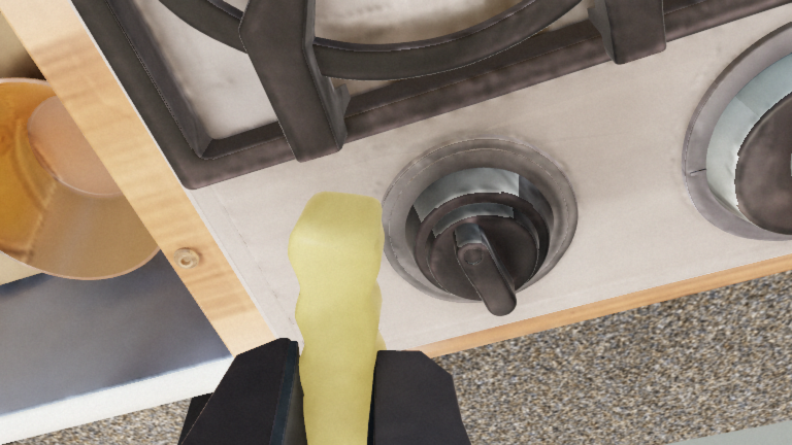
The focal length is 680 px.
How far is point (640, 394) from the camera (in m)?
1.013
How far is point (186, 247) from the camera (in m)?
0.190
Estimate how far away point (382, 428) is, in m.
0.093
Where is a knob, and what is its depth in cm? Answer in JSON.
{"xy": [493, 248], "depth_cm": 15.5}
